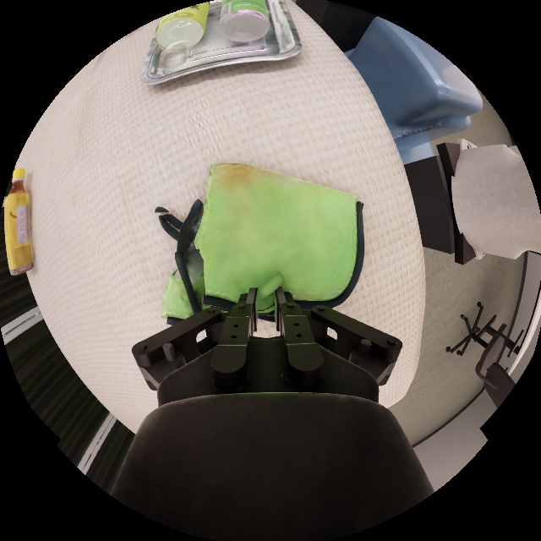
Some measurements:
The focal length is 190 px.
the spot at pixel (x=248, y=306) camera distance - 4.6 in.
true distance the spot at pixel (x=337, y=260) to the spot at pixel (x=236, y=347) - 4.6 in.
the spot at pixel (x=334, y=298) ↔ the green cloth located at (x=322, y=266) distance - 1.4 in.
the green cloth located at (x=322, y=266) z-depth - 6.0 in.
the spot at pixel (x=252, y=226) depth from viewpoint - 5.6 in.
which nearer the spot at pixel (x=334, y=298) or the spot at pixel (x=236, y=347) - The spot at pixel (x=236, y=347).
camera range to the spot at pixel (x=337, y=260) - 6.0 in.
